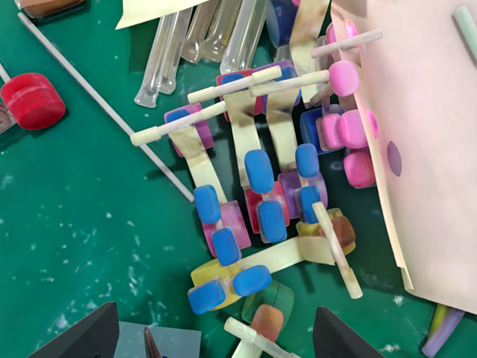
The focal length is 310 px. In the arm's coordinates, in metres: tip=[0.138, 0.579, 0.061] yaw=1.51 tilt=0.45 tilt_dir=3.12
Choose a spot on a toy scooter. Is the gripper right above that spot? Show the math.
Toy scooter: at (219, 234)
Where the gripper would land: (224, 265)
Error right in the picture ~ -0.003 m
Error up in the picture ~ 0.021 m
Picture right, in the arm's axes = (cos(yaw), sin(yaw)) = (cos(1.51), sin(1.51)) = (0.061, 0.998)
Picture up, in the arm's axes = (-sin(yaw), cos(yaw)) = (-0.998, 0.061)
Move = error right * picture right + error up * picture up = -0.003 * (0.061, 0.998) + 0.021 * (-0.998, 0.061) = (-0.021, -0.002) m
New position = tip + move = (0.138, 0.579) + (-0.021, -0.002) = (0.117, 0.577) m
Length of the move = sqrt((-0.021)**2 + (-0.002)**2) = 0.021 m
Lined up (within 0.02 m)? 0.021 >= 0.02, so no
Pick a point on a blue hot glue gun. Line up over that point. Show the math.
Blue hot glue gun: at (153, 351)
Where the gripper would land: (224, 265)
Error right in the picture ~ -0.045 m
Error up in the picture ~ -0.059 m
Picture right, in the arm's axes = (cos(yaw), sin(yaw)) = (cos(1.51), sin(1.51)) = (0.061, 0.998)
Picture up, in the arm's axes = (-sin(yaw), cos(yaw)) = (-0.998, 0.061)
Move = error right * picture right + error up * picture up = -0.045 * (0.061, 0.998) + (-0.059) * (-0.998, 0.061) = (0.056, -0.049) m
New position = tip + move = (0.138, 0.579) + (0.056, -0.049) = (0.194, 0.530) m
Length of the move = sqrt(0.056**2 + (-0.049)**2) = 0.074 m
Already lined up (within 0.02 m)? 0.074 >= 0.02, so no
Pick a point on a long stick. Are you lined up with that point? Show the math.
Long stick: at (82, 80)
Where the gripper would land: (224, 265)
Error right in the picture ~ -0.112 m
Error up in the picture ~ 0.126 m
Picture right, in the arm's axes = (cos(yaw), sin(yaw)) = (cos(1.51), sin(1.51)) = (0.061, 0.998)
Picture up, in the arm's axes = (-sin(yaw), cos(yaw)) = (-0.998, 0.061)
Move = error right * picture right + error up * picture up = -0.112 * (0.061, 0.998) + 0.126 * (-0.998, 0.061) = (-0.133, -0.104) m
New position = tip + move = (0.138, 0.579) + (-0.133, -0.104) = (0.005, 0.475) m
Length of the move = sqrt((-0.133)**2 + (-0.104)**2) = 0.169 m
Lined up (within 0.02 m)? 0.169 >= 0.02, so no
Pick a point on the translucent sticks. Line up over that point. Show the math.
Translucent sticks: at (164, 78)
Where the gripper would land: (224, 265)
Error right in the picture ~ -0.051 m
Error up in the picture ~ 0.130 m
Picture right, in the arm's axes = (cos(yaw), sin(yaw)) = (cos(1.51), sin(1.51)) = (0.061, 0.998)
Picture up, in the arm's axes = (-sin(yaw), cos(yaw)) = (-0.998, 0.061)
Move = error right * picture right + error up * picture up = -0.051 * (0.061, 0.998) + 0.130 * (-0.998, 0.061) = (-0.133, -0.043) m
New position = tip + move = (0.138, 0.579) + (-0.133, -0.043) = (0.005, 0.536) m
Length of the move = sqrt((-0.133)**2 + (-0.043)**2) = 0.140 m
Already lined up (within 0.02 m)? 0.140 >= 0.02, so no
